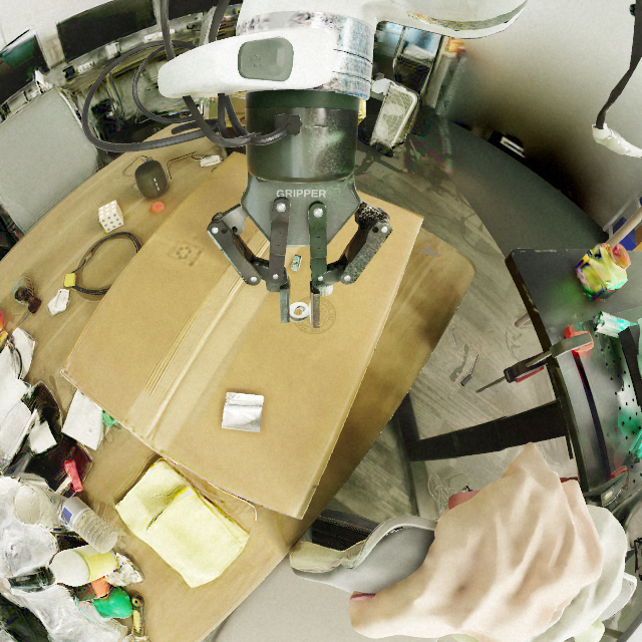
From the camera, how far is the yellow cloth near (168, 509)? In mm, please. around 426 mm
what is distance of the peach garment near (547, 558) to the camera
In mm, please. around 149 mm
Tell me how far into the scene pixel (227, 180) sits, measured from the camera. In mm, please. around 475 mm
